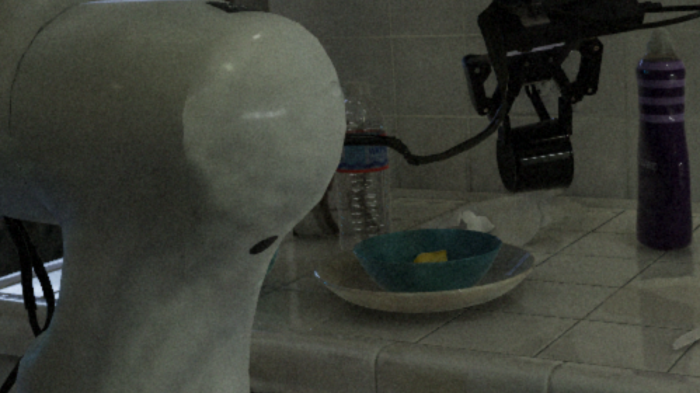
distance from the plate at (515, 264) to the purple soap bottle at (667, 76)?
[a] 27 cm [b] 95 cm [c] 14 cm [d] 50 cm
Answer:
a
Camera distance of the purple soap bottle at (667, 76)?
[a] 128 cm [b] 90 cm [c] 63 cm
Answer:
a
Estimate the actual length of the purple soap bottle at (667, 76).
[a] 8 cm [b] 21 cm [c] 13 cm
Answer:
b
